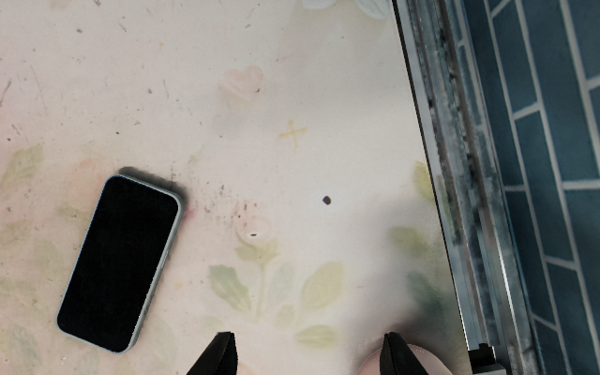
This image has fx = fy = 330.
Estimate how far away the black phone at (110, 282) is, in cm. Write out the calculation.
Physical span ≈ 14.5 cm
Edges: (89, 341), (145, 185)
Span in pixels = √((145 − 89)² + (341 − 185)²) = 166 px
Distance = focal length × physical span / span in pixels = 330 × 14.5 / 166 = 28.8 cm
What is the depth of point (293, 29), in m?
0.305
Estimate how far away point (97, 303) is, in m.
0.292
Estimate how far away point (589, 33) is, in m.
0.199
